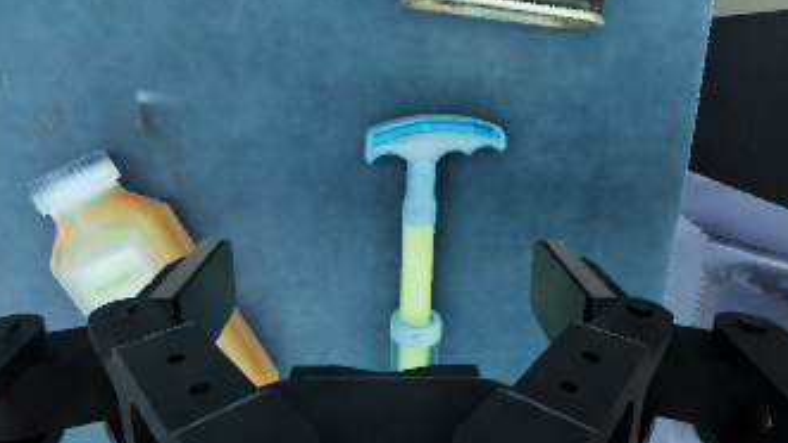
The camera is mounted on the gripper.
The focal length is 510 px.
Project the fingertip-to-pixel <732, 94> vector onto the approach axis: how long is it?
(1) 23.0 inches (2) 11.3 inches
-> (2)
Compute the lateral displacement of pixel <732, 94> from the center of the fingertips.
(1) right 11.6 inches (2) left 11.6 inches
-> (1)
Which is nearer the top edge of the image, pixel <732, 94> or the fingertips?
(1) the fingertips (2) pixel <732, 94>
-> (2)
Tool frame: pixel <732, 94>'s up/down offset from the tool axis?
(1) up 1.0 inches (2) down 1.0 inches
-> (1)
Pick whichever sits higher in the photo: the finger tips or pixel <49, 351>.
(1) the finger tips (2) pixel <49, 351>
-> (1)
